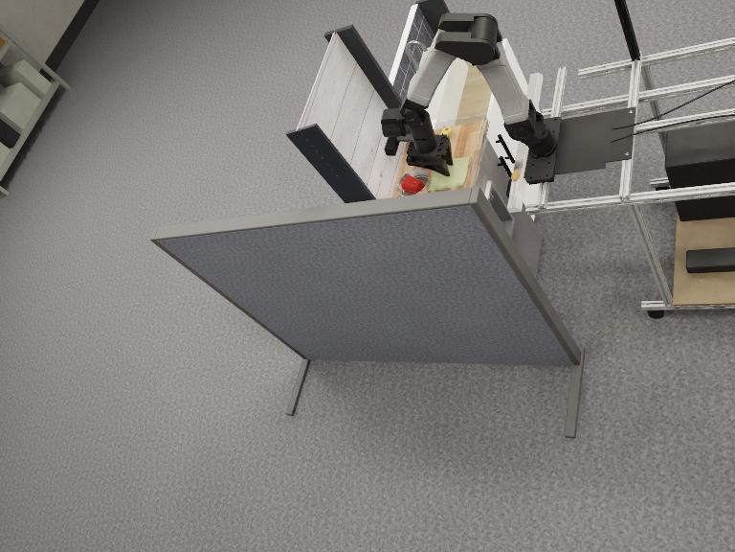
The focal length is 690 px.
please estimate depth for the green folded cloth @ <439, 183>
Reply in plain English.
The green folded cloth @ <439, 183> has a depth from the camera of 6.1 feet.

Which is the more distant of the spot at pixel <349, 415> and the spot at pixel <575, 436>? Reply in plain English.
In this photo, of the spot at pixel <349, 415> and the spot at pixel <575, 436>, the more distant one is the spot at pixel <349, 415>.

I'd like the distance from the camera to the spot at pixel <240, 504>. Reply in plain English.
The spot at pixel <240, 504> sits 7.9 feet from the camera.

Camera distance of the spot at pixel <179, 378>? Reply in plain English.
The depth at the spot at pixel <179, 378> is 9.5 feet.

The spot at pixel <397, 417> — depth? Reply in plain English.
The range from the camera to the spot at pixel <397, 417> is 7.4 feet.

